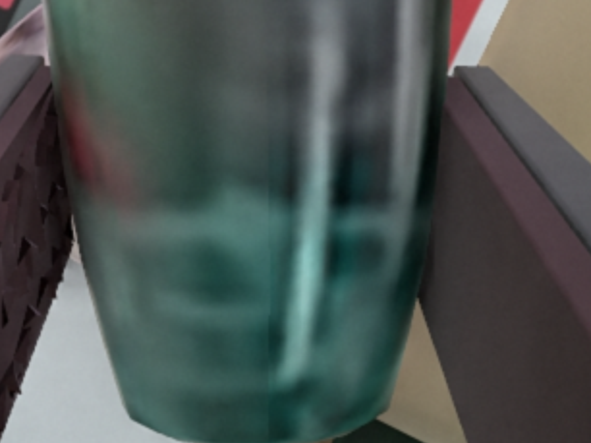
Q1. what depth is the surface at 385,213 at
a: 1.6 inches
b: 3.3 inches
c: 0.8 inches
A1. b

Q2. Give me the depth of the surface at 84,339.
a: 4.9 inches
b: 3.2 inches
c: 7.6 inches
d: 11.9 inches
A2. c

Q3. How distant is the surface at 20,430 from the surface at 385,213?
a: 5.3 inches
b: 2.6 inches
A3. a

